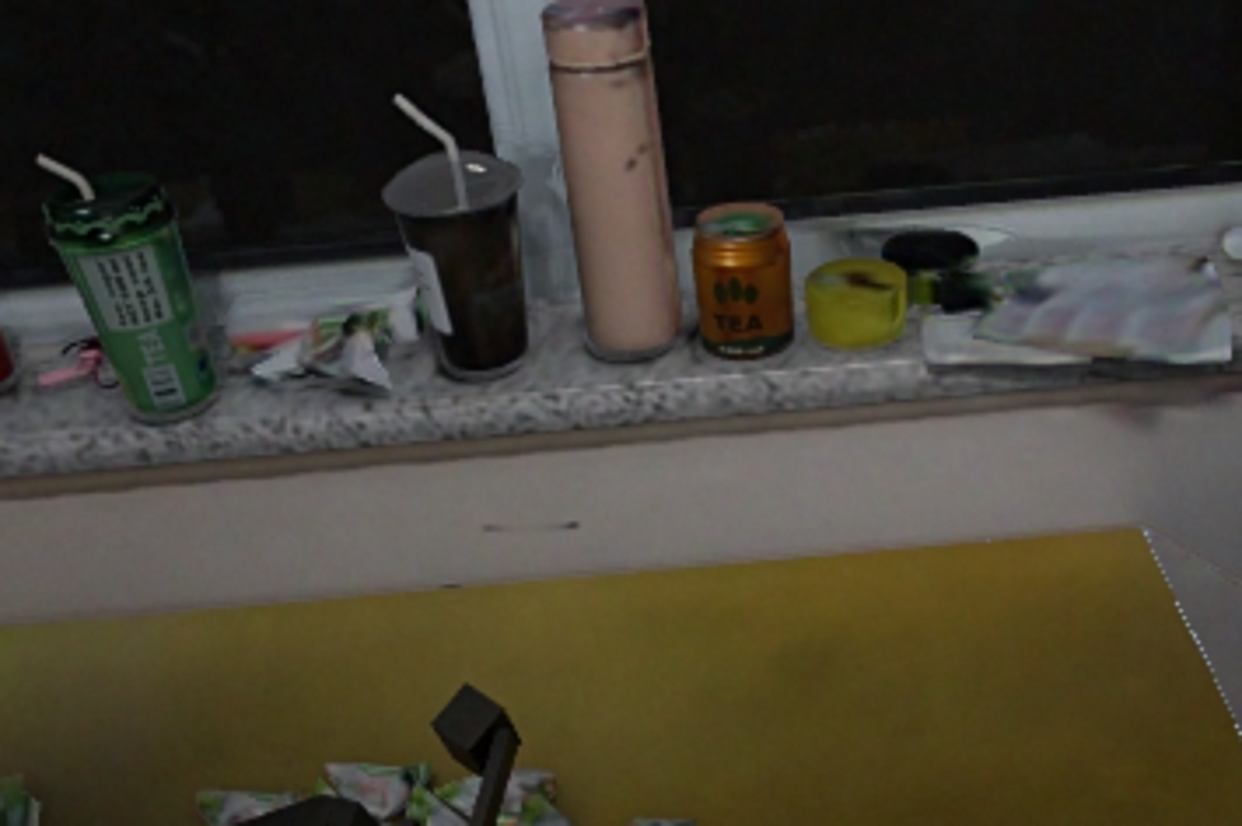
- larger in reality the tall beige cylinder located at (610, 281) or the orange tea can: tall beige cylinder
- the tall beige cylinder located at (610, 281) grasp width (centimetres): 6.7
